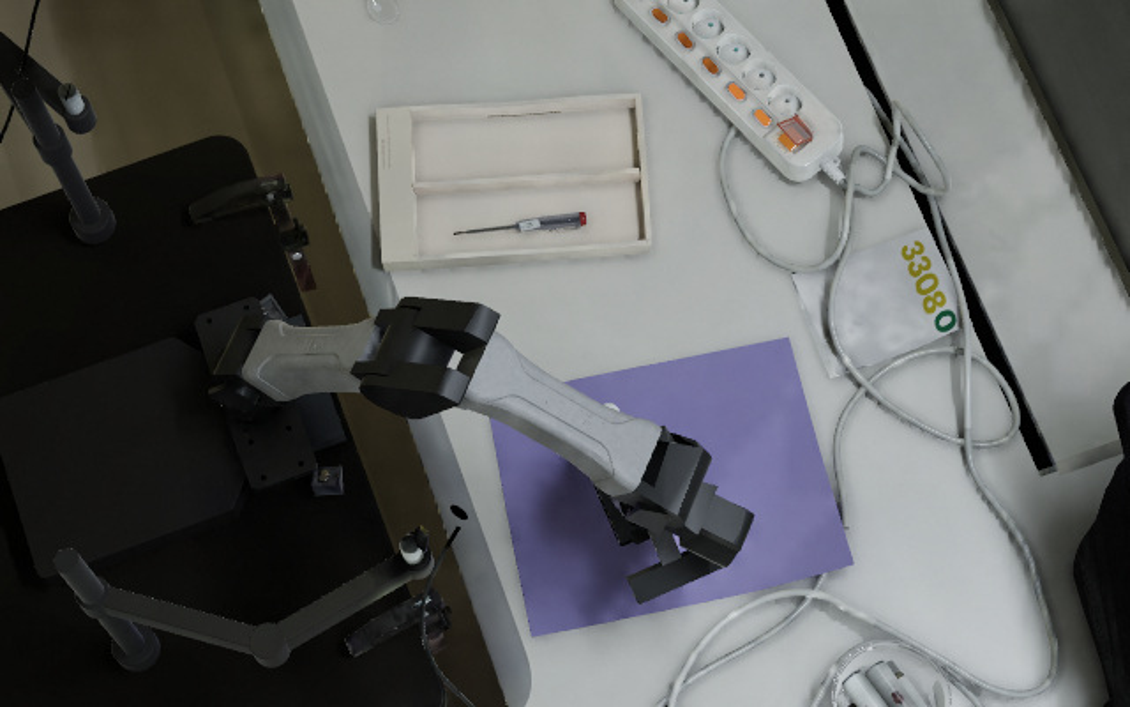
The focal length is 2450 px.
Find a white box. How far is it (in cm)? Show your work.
Position in the image: (544, 147)
Endpoints: (379, 190), (647, 174)
Apparent size = sqrt((647 - 379)^2 + (190 - 174)^2) = 268 px
Physical size: about 28.4 cm
Distance = focal length * physical size / apparent size = 2450 * 28.4 / 268 = 259.6 cm
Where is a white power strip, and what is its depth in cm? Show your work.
Position in the image: (740, 75)
Endpoints: (715, 104), (767, 51)
Apparent size = sqrt((767 - 715)^2 + (104 - 51)^2) = 74 px
Physical size: about 7.9 cm
Distance = focal length * physical size / apparent size = 2450 * 7.9 / 74 = 261.6 cm
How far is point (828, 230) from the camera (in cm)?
258.1
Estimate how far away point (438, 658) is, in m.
3.169
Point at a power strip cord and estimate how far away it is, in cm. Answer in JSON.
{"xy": [850, 235], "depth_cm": 254.9}
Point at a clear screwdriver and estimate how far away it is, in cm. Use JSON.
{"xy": [557, 223], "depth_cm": 257.7}
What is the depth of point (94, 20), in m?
3.531
